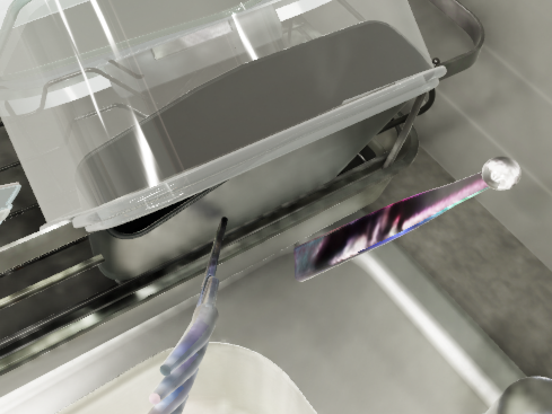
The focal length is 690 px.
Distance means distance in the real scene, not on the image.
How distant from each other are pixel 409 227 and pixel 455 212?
0.199 m

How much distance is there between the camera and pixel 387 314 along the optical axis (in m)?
0.358

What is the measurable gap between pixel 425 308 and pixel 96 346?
0.535 feet

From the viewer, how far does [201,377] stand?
385 mm

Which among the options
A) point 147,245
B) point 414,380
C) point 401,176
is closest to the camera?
point 147,245

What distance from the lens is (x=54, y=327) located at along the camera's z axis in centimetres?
30.7

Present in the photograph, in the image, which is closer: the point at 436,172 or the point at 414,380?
the point at 414,380

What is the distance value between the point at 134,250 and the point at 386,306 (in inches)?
6.44

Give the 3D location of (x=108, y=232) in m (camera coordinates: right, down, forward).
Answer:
(-0.052, 0.008, 0.224)

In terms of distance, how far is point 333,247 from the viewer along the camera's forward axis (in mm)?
242

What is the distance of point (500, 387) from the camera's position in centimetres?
33.4

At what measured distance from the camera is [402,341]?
0.349 metres

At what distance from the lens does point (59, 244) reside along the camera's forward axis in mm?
230

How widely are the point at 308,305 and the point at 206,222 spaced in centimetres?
10.6

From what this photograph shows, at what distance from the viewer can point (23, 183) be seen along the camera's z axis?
0.360 m

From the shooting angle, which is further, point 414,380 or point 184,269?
point 414,380

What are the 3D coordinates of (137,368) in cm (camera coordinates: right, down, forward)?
(-6.4, 7.6, 33.7)

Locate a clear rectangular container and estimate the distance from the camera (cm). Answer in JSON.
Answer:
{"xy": [215, 38], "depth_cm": 20.9}
